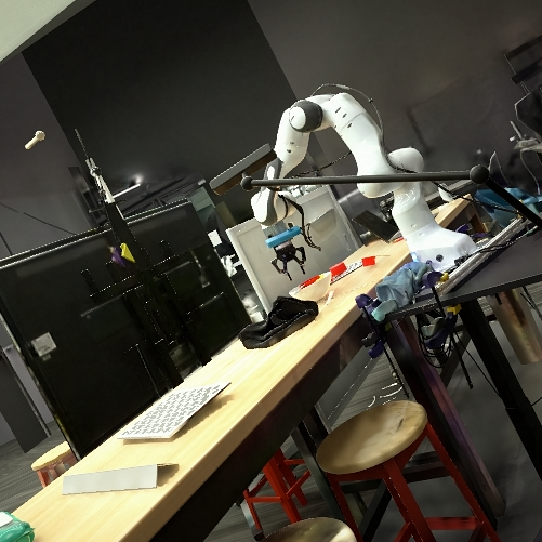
<question>Figure out whether the black cloth at (298, 316) or the stool at (373, 435) is nearer the camera.</question>
<answer>That would be the stool.</answer>
<question>What's the difference between how far point (305, 126) is and how far the white tray at (123, 476) is from the camera in metres? A rough figure will do.</question>
<answer>Approximately 0.7 metres.</answer>
<question>Give me the range from the camera to the checkered calibration plate at (151, 425). Give it in metres. A rough figure will do.</question>
<answer>It's 1.4 metres away.</answer>
<question>depth from camera for the grey-blue cloth at (396, 295)
Give it in metres. A rough figure will do.</question>
<answer>The grey-blue cloth at (396, 295) sits about 1.6 metres away.</answer>
<question>In this picture, how far from the camera is point (296, 347) in metres? A rough figure will do.</question>
<answer>Somewhere near 1.5 metres.</answer>
